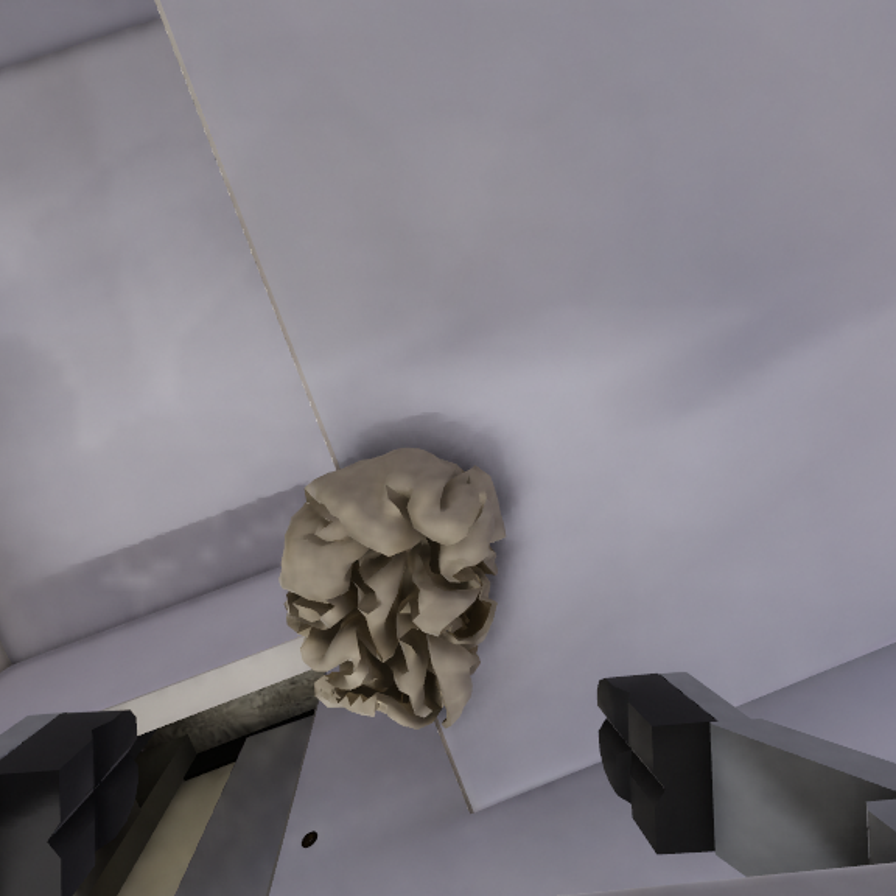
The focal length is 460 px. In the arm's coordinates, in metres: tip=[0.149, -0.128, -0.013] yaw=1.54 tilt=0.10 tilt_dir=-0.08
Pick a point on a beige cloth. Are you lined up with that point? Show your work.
Beige cloth: pixel (367, 602)
Where the gripper would land: (383, 609)
Error right in the image ≈ -0.005 m
Error up in the image ≈ 0.001 m
Image right, in the arm's axes = (cos(yaw), sin(yaw)) = (cos(1.54), sin(1.54)) = (0.031, 1.000)
Image up, in the arm's axes = (-sin(yaw), cos(yaw)) = (-1.000, 0.031)
Move = error right × image right + error up × image up = -0.005 × (0.031, 1.000) + 0.001 × (-1.000, 0.031) = (-0.001, -0.005) m
Goal = tip + move = (0.149, -0.128) + (-0.001, -0.005) = (0.148, -0.133) m
Distance to move = √((-0.001)² + (-0.005)²) = 0.005 m
Lined up (within 0.02 m)? 0.005 < 0.02, so yes
